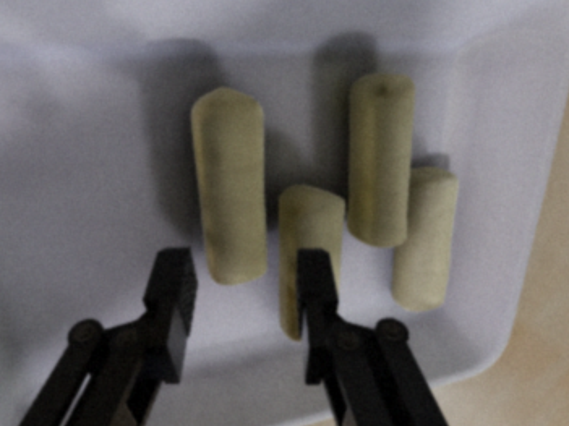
(1) Can you tell if the dough roll at pixel (x=229, y=156) is more than 12 in away from the camera?
A. No
B. Yes
Solution: A.
(2) Along the viewing direction, how far away is the surface at (x=208, y=72)?
A. 5.4 in
B. 3.8 in
C. 1.8 in
D. 2.6 in
Solution: A.
(3) How do the surface at (x=475, y=268) and the surface at (x=370, y=46) compare, which is closer to the camera?
A. the surface at (x=475, y=268)
B. the surface at (x=370, y=46)
Solution: B.
(4) What's the camera's distance to the surface at (x=334, y=44)?
A. 2.9 in
B. 11.6 in
C. 5.8 in
D. 1.4 in
Solution: C.
(5) How much distance separates the camera from the surface at (x=401, y=295)?
A. 3.6 in
B. 7.5 in
C. 1.7 in
Solution: B.
(6) Tell me the distance from the viewpoint to the surface at (x=183, y=227).
A. 6.1 in
B. 10.0 in
Solution: A.
